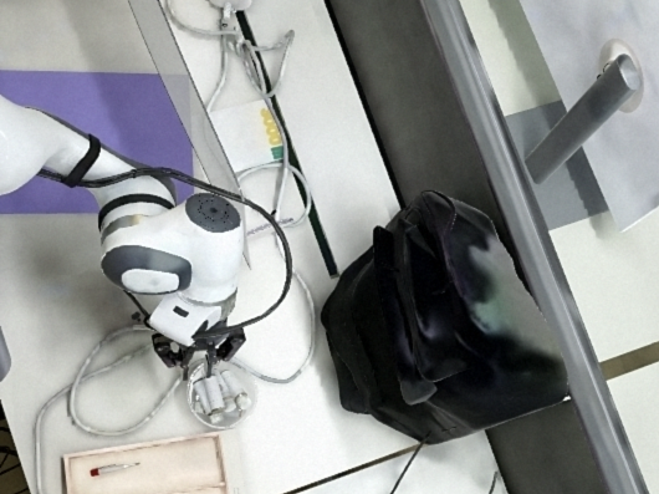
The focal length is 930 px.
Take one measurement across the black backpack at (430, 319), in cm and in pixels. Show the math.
Physical size: about 34.8 cm
Edge pixels: (394, 215), (470, 434)
Size in the image = sqrt((470 - 394)^2 + (434 - 215)^2) = 232 px
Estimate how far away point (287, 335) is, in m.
1.641
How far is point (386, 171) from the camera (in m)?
1.732
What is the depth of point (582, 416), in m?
1.303
